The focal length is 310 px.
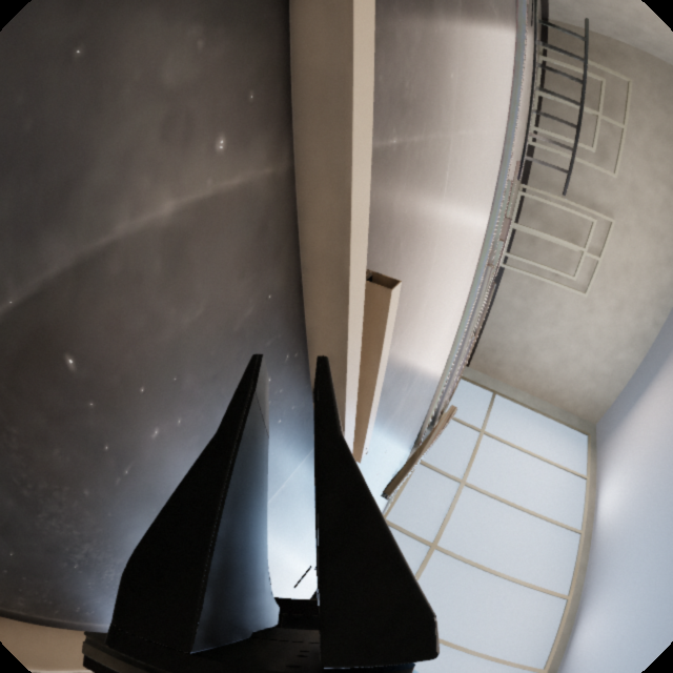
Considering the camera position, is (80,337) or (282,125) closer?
(80,337)

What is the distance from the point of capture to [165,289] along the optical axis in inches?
4.65

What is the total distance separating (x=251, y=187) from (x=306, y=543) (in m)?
0.633

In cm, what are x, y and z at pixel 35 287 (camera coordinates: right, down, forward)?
(-9.9, -1.6, 6.8)

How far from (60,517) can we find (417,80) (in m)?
0.409

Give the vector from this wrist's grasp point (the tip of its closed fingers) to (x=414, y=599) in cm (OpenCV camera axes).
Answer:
(2.7, 3.2, -5.9)

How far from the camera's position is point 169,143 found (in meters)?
0.090

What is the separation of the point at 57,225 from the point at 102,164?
25 mm

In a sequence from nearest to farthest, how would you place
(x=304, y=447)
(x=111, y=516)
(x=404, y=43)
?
1. (x=111, y=516)
2. (x=404, y=43)
3. (x=304, y=447)

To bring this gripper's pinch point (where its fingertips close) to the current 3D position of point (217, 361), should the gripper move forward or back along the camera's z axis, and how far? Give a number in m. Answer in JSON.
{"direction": "forward", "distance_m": 0.063}

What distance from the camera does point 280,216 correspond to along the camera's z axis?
16.0 centimetres

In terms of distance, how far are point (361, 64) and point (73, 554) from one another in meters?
0.288

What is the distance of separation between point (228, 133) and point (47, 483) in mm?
174

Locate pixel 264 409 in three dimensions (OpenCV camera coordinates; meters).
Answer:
(-0.022, 0.022, 0.090)

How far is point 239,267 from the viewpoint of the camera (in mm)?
151

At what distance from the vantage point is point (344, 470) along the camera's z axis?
0.204 feet

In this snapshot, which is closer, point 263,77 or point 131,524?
point 263,77

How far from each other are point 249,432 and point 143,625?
0.178 ft

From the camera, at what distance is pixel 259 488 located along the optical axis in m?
0.083

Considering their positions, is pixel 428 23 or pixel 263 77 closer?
pixel 263 77

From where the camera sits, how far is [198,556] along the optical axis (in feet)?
0.152

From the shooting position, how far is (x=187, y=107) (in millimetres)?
88

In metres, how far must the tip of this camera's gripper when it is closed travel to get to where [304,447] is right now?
0.243

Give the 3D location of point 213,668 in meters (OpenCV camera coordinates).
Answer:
(-0.021, 0.058, 0.029)

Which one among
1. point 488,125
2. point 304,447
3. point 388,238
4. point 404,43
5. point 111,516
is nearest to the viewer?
point 111,516

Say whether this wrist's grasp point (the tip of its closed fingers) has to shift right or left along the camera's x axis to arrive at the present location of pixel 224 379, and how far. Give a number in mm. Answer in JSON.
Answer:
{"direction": "left", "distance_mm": 52}

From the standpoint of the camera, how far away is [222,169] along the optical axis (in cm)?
11.6
